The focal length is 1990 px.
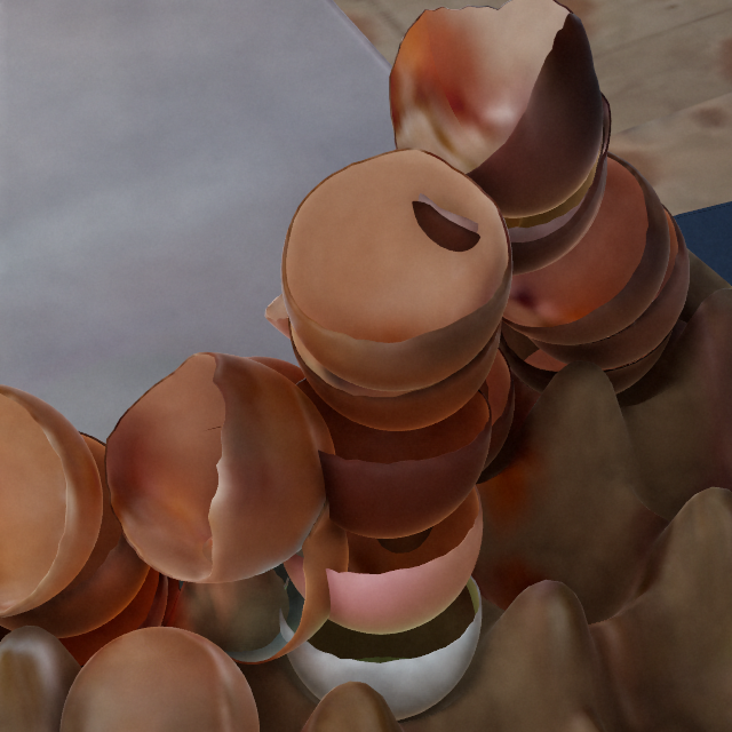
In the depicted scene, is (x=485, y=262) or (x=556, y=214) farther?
(x=556, y=214)

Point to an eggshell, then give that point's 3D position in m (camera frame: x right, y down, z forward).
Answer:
(363, 301), at (-0.001, -0.014, 0.427)

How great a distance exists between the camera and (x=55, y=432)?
1.315 feet

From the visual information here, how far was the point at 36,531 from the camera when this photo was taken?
43.4 centimetres

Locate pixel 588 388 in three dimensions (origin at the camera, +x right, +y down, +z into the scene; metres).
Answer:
(0.051, 0.005, 0.458)

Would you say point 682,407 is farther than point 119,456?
Yes

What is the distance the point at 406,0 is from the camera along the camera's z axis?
2.06 meters

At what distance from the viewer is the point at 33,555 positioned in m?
0.43

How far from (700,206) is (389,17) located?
40.8 centimetres

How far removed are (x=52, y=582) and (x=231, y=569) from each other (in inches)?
1.47

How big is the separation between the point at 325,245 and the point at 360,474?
5.2cm

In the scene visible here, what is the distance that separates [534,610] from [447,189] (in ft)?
0.29

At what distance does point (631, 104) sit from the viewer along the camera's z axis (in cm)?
193.7

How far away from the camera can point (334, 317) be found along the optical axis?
0.42 metres

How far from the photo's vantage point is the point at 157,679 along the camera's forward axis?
0.39 m

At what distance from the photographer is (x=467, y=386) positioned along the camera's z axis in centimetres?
40.7

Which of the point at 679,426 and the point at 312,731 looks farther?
the point at 679,426

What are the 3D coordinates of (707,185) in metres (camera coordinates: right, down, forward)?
(0.318, -0.168, 1.851)
